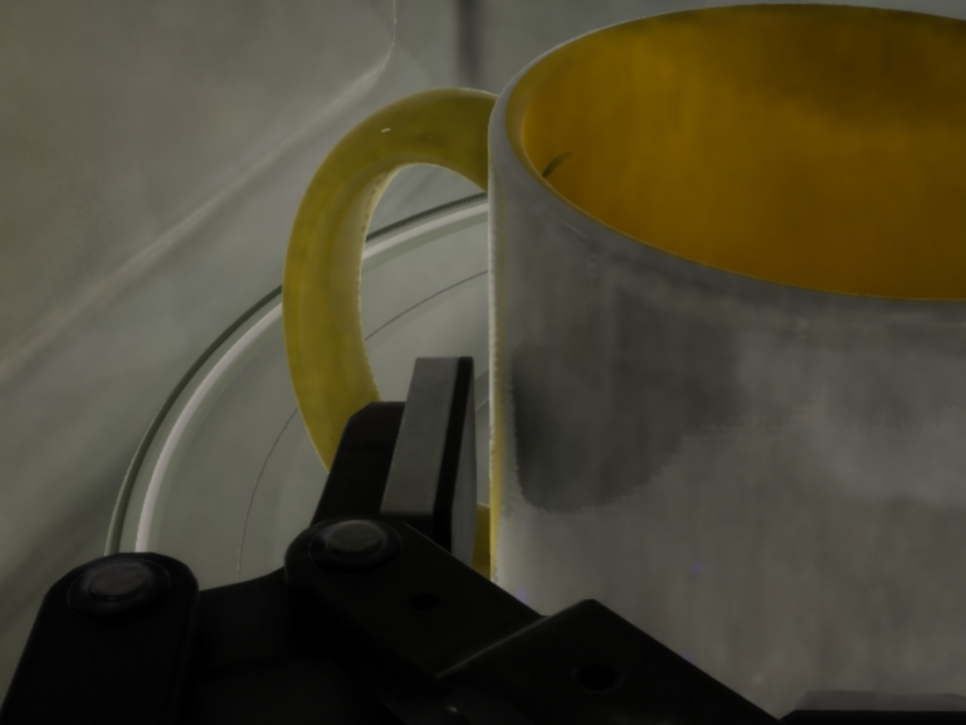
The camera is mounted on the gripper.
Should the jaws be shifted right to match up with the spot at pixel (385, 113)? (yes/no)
no
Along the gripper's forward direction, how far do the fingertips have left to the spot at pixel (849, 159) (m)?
The spot at pixel (849, 159) lies ahead of the gripper tips, along the gripper axis, by 0.033 m.
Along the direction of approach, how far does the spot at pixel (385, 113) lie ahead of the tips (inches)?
In the pointing direction, the distance still to close between the jaws and the spot at pixel (385, 113) is 0.7 in.
